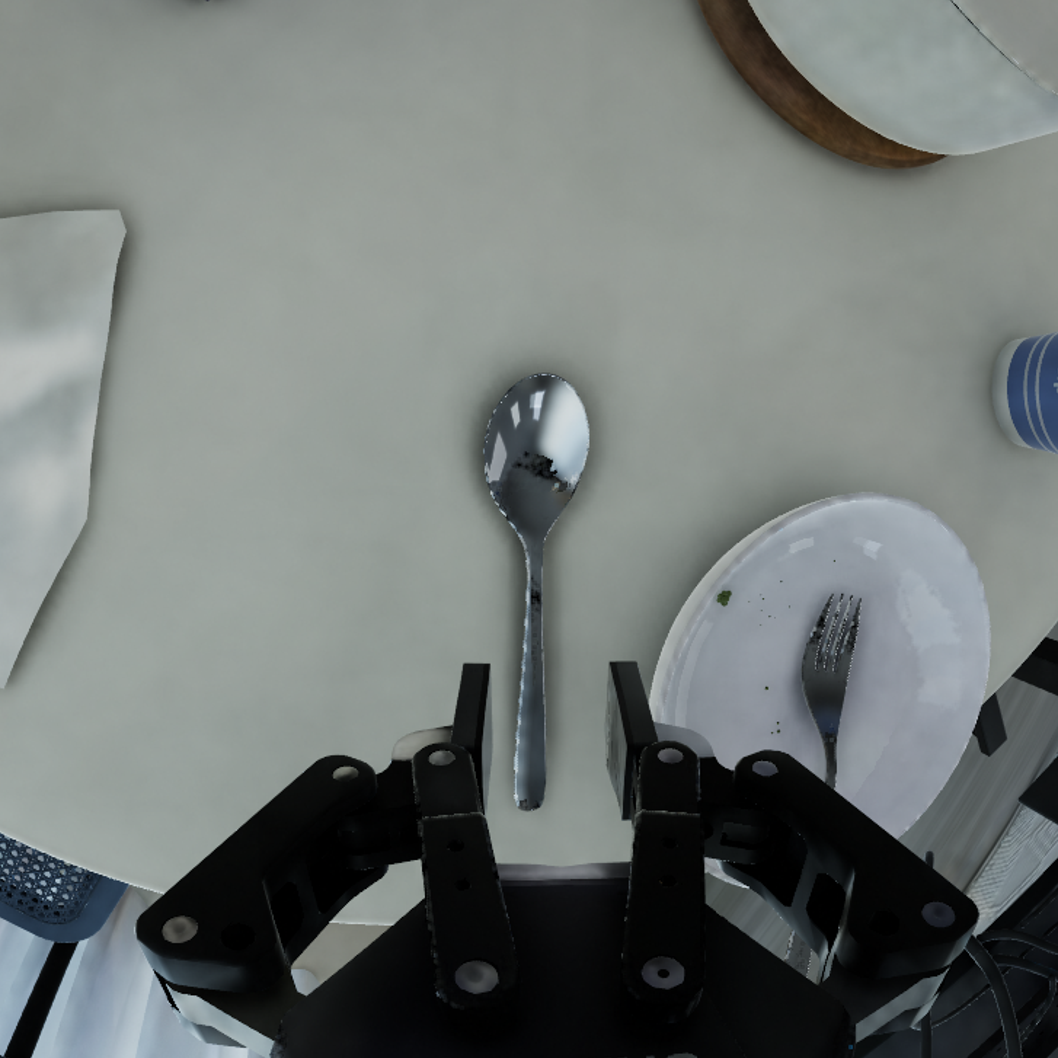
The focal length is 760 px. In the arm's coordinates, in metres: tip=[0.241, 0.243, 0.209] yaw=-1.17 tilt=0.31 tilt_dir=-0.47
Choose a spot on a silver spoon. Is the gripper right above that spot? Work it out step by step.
Silver spoon: at (520, 478)
Spot straight below the gripper: (473, 595)
Gap right in the picture ≈ 0.019 m
Gap up in the picture ≈ 0.046 m
Picture right, in the arm's axes = (cos(yaw), sin(yaw)) = (cos(-1.17), sin(-1.17)) = (0.390, -0.921)
Picture up, in the arm's axes = (-sin(yaw), cos(yaw)) = (0.921, 0.390)
Move = gap right × picture right + gap up × picture up = 0.019 × (0.390, -0.921) + 0.046 × (0.921, 0.390) = (0.050, 0.000) m
New position = tip + move = (0.241, 0.243) + (0.050, 0.000) = (0.291, 0.243) m
Distance to move = √(0.050² + 0.000²) = 0.050 m
Lined up (within 0.02 m)? 0.050 ≥ 0.02, so no
